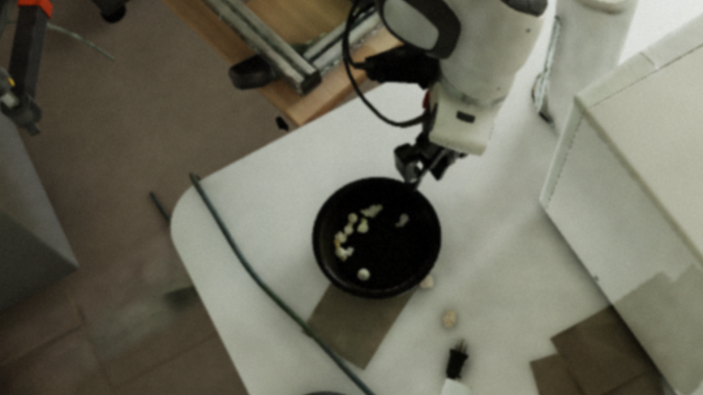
**Question:** distance the dark green cord at pixel (321, 342) and point (3, 181)
**Answer:** About 103.0 centimeters, straight-line.

**Question:** distance the black bowl at pixel (378, 247) and point (192, 320)
**Answer:** About 90.8 centimeters, straight-line.

**Question:** distance point (410, 106) and point (201, 210)
**Answer:** About 36.0 centimeters, straight-line.

**Question:** distance point (158, 374) and point (622, 175)
**Answer:** About 134.2 centimeters, straight-line.

**Question:** For point (622, 175) and the black bowl at pixel (378, 247), whose distance to the camera is larger?
**Answer:** My answer is the black bowl at pixel (378, 247).

